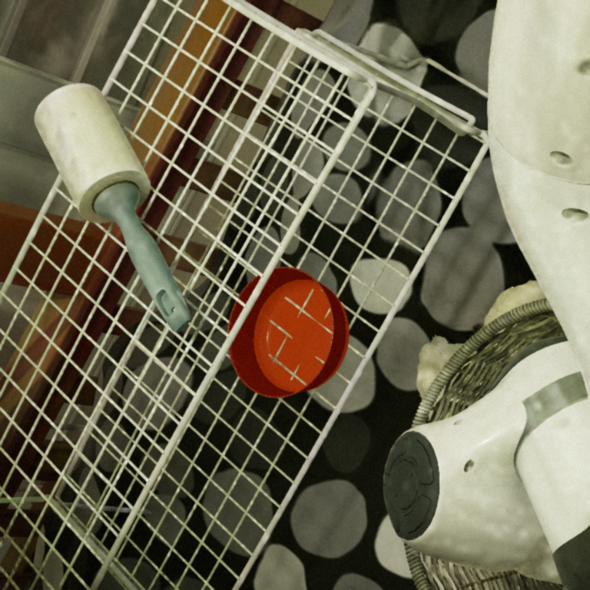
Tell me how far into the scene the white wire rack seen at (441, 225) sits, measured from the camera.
108.1 centimetres
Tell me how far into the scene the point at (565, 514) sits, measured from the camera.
71.5 centimetres
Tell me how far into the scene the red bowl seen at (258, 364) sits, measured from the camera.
115.9 centimetres
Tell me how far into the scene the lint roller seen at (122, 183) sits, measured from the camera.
98.9 centimetres
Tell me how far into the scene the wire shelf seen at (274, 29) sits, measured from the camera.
95.2 centimetres
